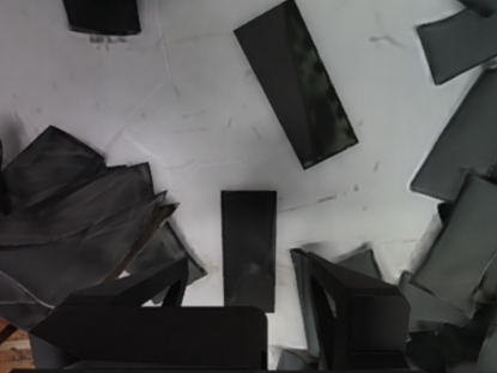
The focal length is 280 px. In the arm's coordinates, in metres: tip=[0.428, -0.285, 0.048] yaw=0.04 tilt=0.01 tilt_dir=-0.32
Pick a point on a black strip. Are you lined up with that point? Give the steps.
Black strip: at (258, 248)
Spot straight below the gripper: (252, 219)
Offset right in the image ≈ 0.004 m
Offset up in the image ≈ -0.027 m
Image right, in the arm's axes = (cos(yaw), sin(yaw)) = (cos(0.04), sin(0.04)) = (0.999, 0.040)
Image up, in the arm's axes = (-sin(yaw), cos(yaw)) = (-0.040, 0.999)
Move = offset right × image right + offset up × image up = 0.004 × (0.999, 0.040) + (-0.027) × (-0.040, 0.999) = (0.005, -0.027) m
Goal = tip + move = (0.428, -0.285) + (0.005, -0.027) = (0.433, -0.312) m
Distance to move = √(0.005² + (-0.027)²) = 0.027 m
Lined up (within 0.02 m)? 0.027 ≥ 0.02, so no
